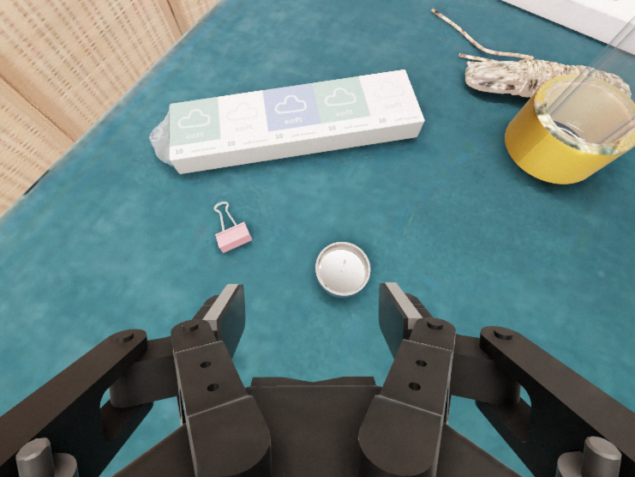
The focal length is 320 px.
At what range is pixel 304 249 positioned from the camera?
33.0 cm

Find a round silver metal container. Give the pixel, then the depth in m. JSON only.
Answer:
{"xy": [348, 262], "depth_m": 0.319}

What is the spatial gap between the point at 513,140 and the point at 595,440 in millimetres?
367

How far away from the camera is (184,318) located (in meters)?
0.306

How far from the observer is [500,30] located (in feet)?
1.437

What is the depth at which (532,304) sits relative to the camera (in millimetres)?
317

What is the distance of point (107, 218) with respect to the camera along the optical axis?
0.338m

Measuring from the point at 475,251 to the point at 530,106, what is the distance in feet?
0.523

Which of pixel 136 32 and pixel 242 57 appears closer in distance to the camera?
pixel 242 57

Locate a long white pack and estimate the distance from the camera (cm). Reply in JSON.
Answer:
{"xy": [223, 123], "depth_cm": 34.5}

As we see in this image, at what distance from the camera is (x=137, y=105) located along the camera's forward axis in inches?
15.31

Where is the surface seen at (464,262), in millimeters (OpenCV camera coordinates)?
(142, 20, 329)

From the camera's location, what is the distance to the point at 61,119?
2.528ft

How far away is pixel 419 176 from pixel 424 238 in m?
0.073

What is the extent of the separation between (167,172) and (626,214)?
1.625 feet

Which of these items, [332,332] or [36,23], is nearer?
[332,332]

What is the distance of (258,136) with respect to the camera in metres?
0.340

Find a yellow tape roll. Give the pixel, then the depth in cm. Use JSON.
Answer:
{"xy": [543, 149], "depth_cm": 33.0}

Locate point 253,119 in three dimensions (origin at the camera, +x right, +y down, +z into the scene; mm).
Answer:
(-74, -135, 347)
